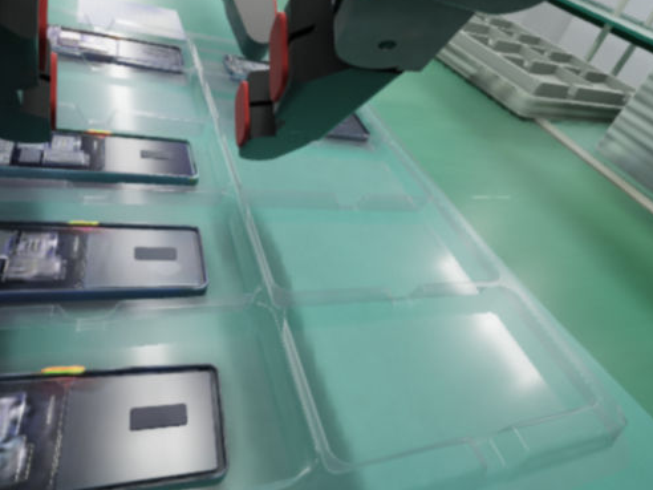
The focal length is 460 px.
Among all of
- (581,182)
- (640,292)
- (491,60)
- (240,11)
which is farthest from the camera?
(491,60)

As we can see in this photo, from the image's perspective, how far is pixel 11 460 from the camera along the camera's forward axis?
0.541ft

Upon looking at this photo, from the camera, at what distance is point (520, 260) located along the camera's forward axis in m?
0.398

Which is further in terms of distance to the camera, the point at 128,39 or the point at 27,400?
the point at 128,39

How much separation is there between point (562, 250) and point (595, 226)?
0.095 meters

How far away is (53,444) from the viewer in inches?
6.85

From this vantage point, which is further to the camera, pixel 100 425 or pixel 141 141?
pixel 141 141

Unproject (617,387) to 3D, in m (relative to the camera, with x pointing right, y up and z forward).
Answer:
(0.190, -0.092, 0.302)

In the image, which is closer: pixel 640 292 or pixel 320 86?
pixel 320 86

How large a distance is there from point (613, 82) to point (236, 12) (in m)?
0.860

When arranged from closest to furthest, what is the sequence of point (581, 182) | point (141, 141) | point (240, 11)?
point (141, 141)
point (240, 11)
point (581, 182)

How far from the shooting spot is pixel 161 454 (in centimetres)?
18.1

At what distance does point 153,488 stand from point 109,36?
44.4cm

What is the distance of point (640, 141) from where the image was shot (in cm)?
63.0

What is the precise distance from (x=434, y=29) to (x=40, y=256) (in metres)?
0.214

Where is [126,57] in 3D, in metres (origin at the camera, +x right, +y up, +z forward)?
(-0.189, 0.177, 0.432)

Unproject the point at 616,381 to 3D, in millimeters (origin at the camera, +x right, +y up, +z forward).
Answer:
(192, -90, 305)

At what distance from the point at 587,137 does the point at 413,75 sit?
29.4cm

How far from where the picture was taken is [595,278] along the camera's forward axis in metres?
0.412

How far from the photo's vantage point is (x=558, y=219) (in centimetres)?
48.0

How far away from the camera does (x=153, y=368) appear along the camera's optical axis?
0.676 feet

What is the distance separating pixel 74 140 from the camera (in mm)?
315

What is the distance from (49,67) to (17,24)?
0.084 metres
